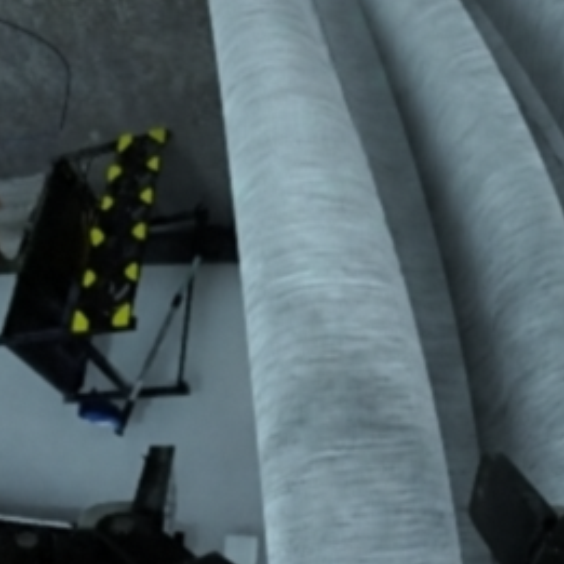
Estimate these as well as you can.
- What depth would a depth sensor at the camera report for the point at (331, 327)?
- 0.200 metres
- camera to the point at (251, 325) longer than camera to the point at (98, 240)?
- Nope
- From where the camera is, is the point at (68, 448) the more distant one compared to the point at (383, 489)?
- Yep
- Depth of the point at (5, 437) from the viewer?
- 1.476 metres
